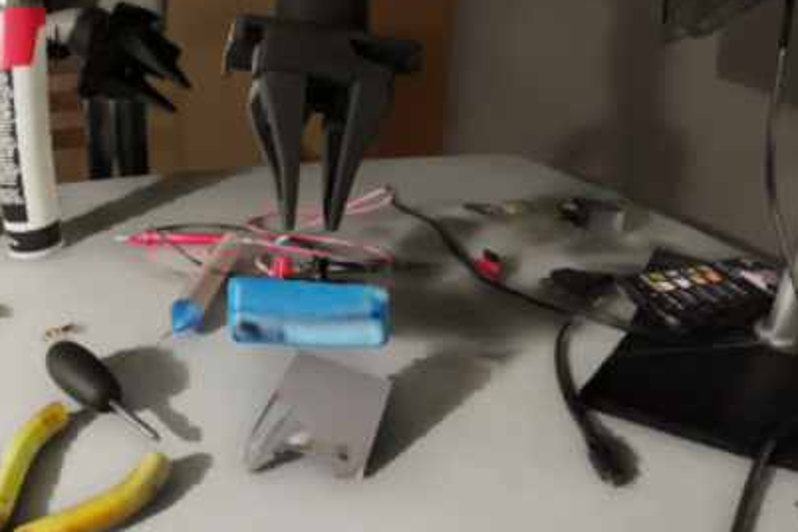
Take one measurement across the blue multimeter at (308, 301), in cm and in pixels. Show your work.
Physical span ≈ 6.4 cm
Edge pixels: (228, 301), (389, 301)
Apparent span = 389 - 228 = 161 px
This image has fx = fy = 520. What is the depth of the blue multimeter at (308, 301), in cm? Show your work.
Distance from the camera = focal length · physical span / apparent span = 520 · 6.4 / 161 = 20.7 cm
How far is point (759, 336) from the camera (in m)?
0.30
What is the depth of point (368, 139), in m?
0.26
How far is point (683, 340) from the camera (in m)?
0.30
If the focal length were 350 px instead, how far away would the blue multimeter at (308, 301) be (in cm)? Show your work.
Distance from the camera = focal length · physical span / apparent span = 350 · 6.4 / 161 = 13.9 cm
